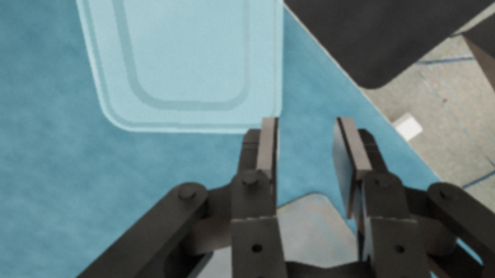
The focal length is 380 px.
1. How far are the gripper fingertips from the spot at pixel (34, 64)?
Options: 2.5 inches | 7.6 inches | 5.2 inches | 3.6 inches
7.6 inches
